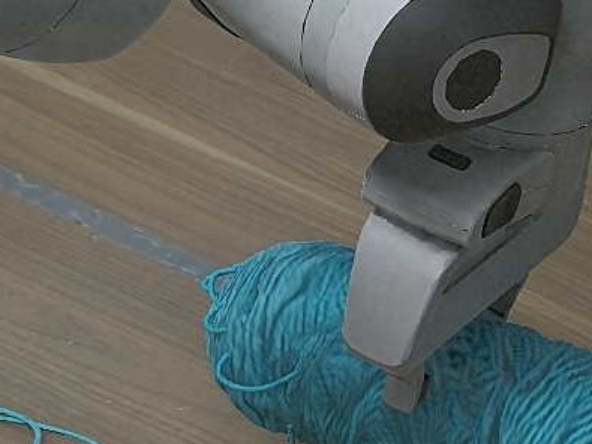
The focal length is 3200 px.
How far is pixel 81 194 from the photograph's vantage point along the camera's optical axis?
6.417 feet

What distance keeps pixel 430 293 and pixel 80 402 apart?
34.6 cm

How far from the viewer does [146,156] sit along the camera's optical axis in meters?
1.987

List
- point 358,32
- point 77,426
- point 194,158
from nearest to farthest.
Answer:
point 358,32 → point 77,426 → point 194,158

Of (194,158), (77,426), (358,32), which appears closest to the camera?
(358,32)

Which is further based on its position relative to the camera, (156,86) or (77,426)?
(156,86)

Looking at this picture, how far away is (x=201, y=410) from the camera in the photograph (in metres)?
1.822

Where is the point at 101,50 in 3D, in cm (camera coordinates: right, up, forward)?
(-8.0, 7.1, 131.7)

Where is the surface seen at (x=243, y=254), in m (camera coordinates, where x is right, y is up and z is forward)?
(-0.032, -0.019, 1.925)

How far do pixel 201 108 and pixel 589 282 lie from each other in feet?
0.915

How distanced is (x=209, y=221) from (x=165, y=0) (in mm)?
632

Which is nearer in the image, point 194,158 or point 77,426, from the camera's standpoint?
point 77,426

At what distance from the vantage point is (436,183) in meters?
1.535

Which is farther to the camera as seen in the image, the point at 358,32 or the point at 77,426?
the point at 77,426

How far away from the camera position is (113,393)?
5.995ft

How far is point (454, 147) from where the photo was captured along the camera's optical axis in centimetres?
155.3

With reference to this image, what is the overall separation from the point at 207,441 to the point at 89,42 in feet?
1.759

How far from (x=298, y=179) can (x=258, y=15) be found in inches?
18.74

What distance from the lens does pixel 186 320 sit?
187.8 centimetres

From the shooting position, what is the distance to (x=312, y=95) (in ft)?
6.705

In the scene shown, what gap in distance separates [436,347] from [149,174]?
0.427 m

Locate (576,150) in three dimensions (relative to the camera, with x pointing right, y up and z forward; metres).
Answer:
(0.138, 0.035, 1.572)

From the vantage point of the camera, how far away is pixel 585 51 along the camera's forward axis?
153.4cm
